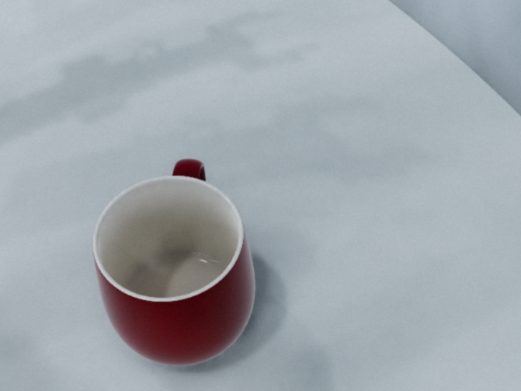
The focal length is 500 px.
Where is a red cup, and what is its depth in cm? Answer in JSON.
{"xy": [147, 242], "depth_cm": 32.2}
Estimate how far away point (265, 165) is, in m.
0.391
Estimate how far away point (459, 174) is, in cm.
39.0
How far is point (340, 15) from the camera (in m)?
0.521
